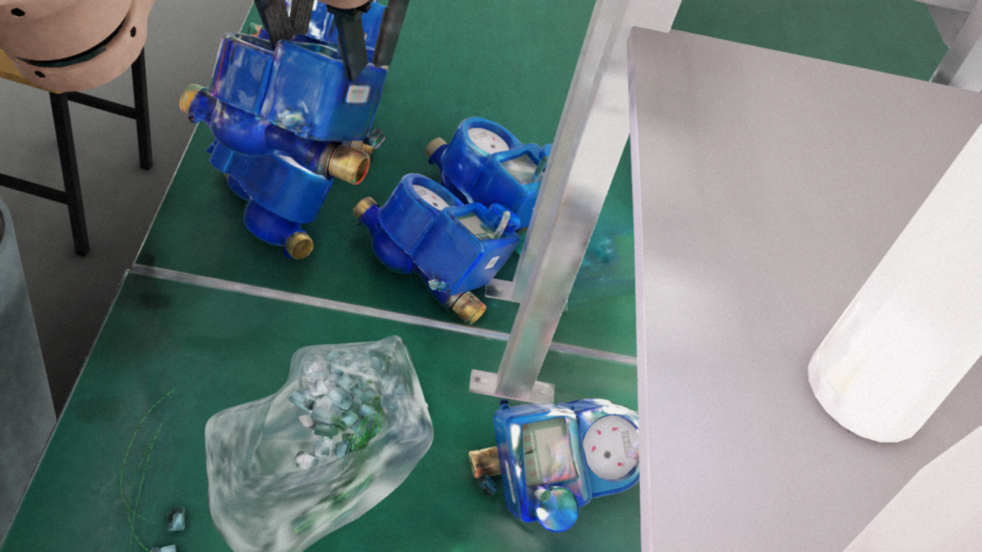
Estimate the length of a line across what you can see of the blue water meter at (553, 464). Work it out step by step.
True span ≈ 12.2 cm
Endpoints: (553, 404), (554, 531)
Span in pixels = sqrt((554 - 553)^2 + (531 - 404)^2) = 127 px
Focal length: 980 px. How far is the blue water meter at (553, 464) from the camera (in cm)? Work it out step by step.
Distance = focal length * true span / span in pixels = 980 * 12.2 / 127 = 94.1 cm
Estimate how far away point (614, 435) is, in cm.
95.1
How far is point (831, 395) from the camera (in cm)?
50.0
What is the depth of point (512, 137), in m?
1.228
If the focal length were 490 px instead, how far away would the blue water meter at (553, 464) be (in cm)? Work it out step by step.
Distance = focal length * true span / span in pixels = 490 * 12.2 / 127 = 47.1 cm
